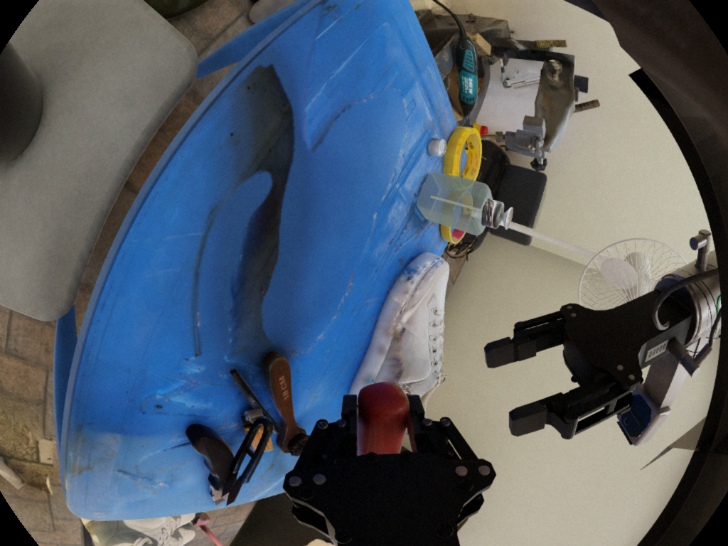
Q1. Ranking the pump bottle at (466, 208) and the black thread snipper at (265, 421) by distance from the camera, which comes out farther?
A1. pump bottle

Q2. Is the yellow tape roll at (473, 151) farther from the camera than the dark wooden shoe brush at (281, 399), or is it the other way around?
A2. yellow tape roll

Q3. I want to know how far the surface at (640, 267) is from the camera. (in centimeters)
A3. 59.6

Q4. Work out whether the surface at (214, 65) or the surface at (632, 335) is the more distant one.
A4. surface at (214, 65)

